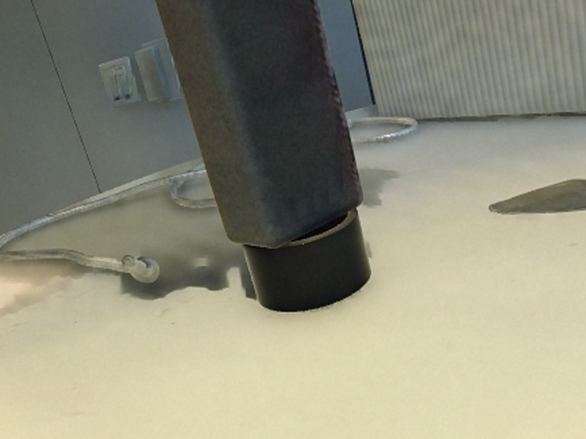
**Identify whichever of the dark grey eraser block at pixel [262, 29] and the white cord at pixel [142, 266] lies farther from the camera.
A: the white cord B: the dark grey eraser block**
A

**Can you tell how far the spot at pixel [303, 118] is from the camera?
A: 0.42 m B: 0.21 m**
B

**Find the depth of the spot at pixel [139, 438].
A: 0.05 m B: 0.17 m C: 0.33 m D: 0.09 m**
B

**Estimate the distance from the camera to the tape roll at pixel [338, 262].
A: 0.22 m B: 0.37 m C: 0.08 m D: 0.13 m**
A

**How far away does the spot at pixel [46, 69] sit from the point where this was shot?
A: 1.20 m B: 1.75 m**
B

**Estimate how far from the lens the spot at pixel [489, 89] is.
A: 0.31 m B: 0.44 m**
B

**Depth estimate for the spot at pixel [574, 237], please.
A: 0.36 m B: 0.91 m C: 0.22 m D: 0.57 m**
C

